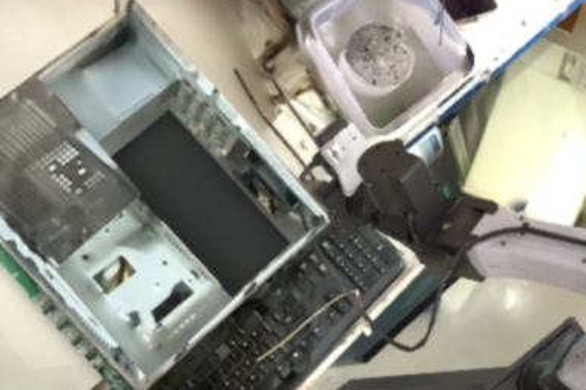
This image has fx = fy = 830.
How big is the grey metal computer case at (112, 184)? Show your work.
Physical span ≈ 32.5 cm
Edge pixels: (20, 84), (230, 313)
Apparent span = √((230 - 20)² + (313 - 84)²) = 311 px
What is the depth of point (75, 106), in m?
0.904
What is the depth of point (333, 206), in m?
0.973
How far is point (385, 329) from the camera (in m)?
1.609
